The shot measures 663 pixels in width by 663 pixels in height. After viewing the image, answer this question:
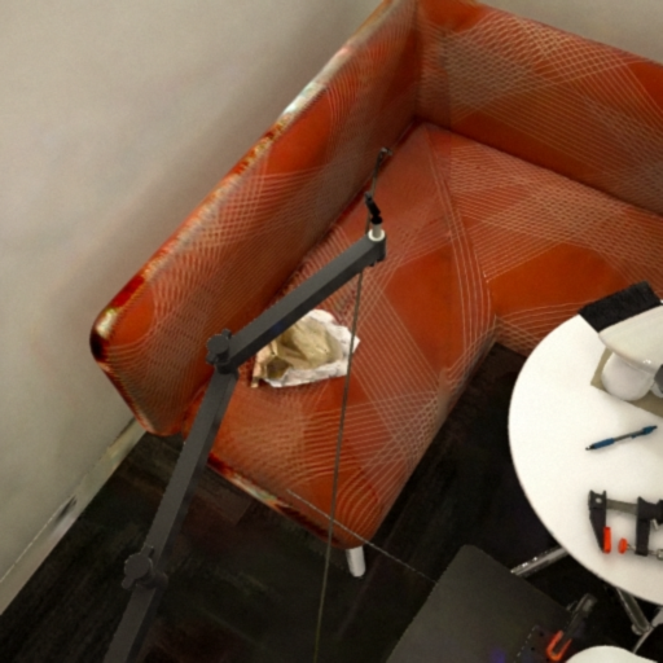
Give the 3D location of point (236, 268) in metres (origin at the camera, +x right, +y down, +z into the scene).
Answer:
(-0.216, -0.143, 1.701)

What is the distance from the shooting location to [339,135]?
1850mm

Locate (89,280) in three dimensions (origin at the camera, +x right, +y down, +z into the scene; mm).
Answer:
(-545, -115, 1688)

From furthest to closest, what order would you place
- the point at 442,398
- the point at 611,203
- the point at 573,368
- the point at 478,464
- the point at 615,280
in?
the point at 478,464, the point at 611,203, the point at 615,280, the point at 442,398, the point at 573,368

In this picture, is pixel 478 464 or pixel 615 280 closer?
pixel 615 280

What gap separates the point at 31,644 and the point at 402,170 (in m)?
1.60

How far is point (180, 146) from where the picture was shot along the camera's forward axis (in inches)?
69.49

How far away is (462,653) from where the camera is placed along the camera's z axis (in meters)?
1.12

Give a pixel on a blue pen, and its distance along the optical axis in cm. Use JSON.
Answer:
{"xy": [614, 440], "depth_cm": 136.5}

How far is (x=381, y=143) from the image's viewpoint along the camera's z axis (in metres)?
2.09

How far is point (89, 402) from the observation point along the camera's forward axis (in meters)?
1.91

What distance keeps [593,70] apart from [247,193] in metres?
0.89

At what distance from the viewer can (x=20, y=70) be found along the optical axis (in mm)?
1273

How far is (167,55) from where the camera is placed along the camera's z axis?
1583 mm

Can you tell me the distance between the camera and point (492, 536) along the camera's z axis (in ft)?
6.63

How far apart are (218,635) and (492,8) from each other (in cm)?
175.5

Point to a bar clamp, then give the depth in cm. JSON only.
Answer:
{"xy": [641, 541], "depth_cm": 126.9}

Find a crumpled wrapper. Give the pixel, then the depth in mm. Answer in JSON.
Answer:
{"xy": [306, 376], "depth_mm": 1773}

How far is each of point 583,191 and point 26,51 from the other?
1414 millimetres

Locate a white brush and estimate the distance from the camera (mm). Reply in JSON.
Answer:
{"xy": [611, 317], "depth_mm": 1345}

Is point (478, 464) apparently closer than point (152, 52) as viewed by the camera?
No
